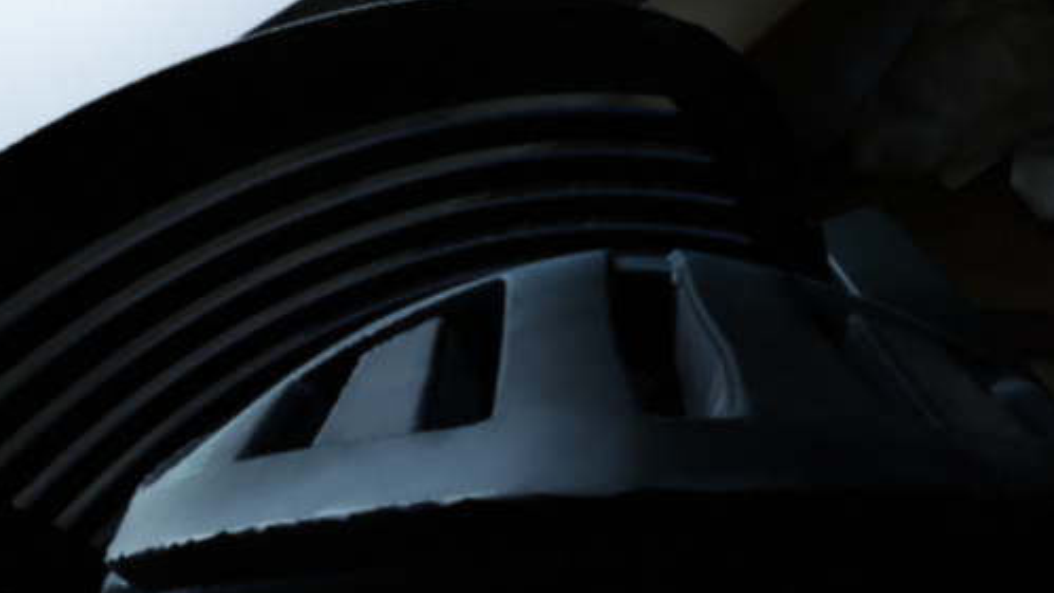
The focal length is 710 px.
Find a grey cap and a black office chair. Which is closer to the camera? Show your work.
Grey cap: at (1046, 98), depth ≈ 62.3 cm
Black office chair: at (125, 129), depth ≈ 30.5 cm
Compare the depths: 30.5 < 62.3
Closer: black office chair
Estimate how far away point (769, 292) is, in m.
0.151
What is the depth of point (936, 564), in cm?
7.0
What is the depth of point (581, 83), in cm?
31.7
